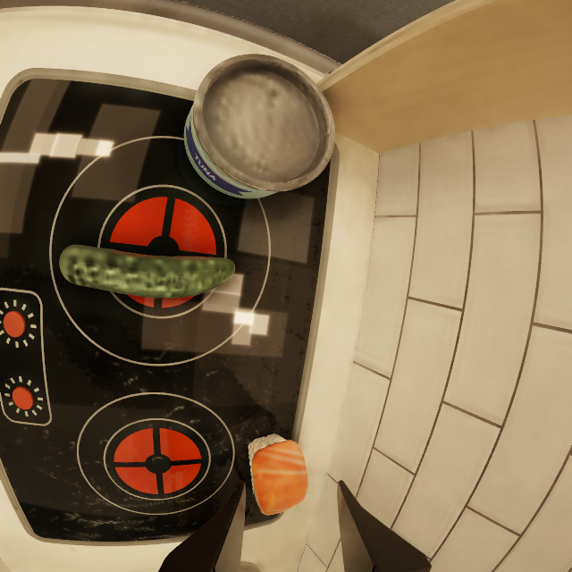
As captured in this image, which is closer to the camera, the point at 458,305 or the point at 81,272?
the point at 81,272

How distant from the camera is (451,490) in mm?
110

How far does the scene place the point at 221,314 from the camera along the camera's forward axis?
139mm

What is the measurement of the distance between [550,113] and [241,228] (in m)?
0.164

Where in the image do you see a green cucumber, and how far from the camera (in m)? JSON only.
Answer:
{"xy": [158, 284], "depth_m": 0.107}

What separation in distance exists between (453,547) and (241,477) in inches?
5.39

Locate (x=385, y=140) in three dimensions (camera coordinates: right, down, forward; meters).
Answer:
(0.063, -0.092, 0.162)

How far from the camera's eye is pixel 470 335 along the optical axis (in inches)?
4.77

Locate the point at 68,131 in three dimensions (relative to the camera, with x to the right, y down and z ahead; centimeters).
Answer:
(-9.7, -6.9, 9.2)

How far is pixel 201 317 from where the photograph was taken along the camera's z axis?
0.135m

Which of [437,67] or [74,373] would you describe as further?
[74,373]

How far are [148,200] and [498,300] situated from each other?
165mm

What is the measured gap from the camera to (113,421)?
0.116m

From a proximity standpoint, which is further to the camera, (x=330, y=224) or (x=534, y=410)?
(x=330, y=224)

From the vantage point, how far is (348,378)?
0.192 meters

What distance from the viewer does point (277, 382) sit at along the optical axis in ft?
0.524

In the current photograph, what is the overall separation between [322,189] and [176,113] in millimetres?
89

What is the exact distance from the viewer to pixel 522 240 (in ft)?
0.329
